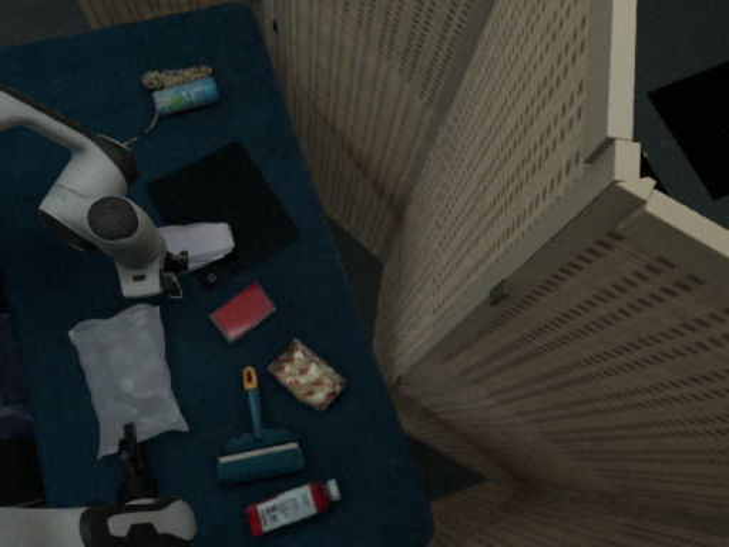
Prompt: In this picture, how far from the camera is the shiny patterned packet at <312, 388>? A rough figure will do.
Response: roughly 1.2 m

Prompt: What distance separates the red juice bottle at <309, 495> from the camera? A rough figure will do.
Response: roughly 1.1 m

Prompt: how far away is the translucent white bag at <121, 386> from the camera in this shot
A rough figure will do.
Response: roughly 1.2 m

Prompt: the teal lint roller at <257, 455> or the light blue drink can at <194, 93> nearer to camera
Response: the teal lint roller

Prompt: From the camera's point of view, is the red flat box at <252, 298> more than 2 m away?
Response: no

